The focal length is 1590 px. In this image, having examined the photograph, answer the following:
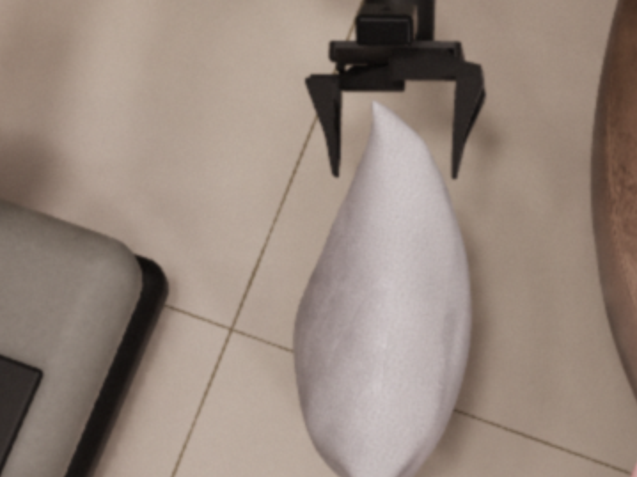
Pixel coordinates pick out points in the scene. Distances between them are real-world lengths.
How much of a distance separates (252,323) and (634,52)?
20.45 inches

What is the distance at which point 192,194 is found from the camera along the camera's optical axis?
162.1 centimetres

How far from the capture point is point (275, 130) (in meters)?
1.636

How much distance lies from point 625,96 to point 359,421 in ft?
1.080

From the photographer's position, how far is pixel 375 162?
3.897 feet

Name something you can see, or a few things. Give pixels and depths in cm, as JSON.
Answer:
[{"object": "grey pillow", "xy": [366, 312], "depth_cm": 116.7}]

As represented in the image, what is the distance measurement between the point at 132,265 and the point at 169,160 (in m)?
0.234

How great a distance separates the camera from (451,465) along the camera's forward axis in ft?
5.033

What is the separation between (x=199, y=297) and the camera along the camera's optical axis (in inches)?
62.66

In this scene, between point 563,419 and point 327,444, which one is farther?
point 563,419

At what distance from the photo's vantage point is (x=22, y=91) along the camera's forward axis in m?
1.661

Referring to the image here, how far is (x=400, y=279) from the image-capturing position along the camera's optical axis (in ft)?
3.820

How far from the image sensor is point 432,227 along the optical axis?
1.189 metres

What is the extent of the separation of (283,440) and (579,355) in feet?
0.985

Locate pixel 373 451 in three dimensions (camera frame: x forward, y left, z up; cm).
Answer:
(113.7, -3.9, -15.1)

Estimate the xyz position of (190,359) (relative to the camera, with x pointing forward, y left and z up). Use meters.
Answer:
(1.575, 0.126, -0.118)
